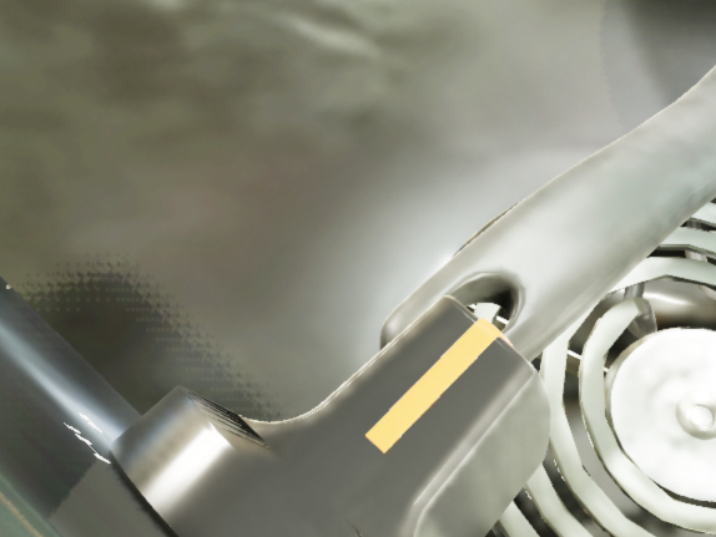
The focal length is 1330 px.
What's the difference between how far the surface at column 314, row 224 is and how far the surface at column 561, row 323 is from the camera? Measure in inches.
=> 5.1 inches
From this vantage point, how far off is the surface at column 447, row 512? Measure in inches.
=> 5.3 inches
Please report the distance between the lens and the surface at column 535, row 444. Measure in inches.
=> 6.1 inches
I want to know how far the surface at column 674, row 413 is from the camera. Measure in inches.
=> 15.4 inches
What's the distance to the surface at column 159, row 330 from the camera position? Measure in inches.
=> 16.1 inches
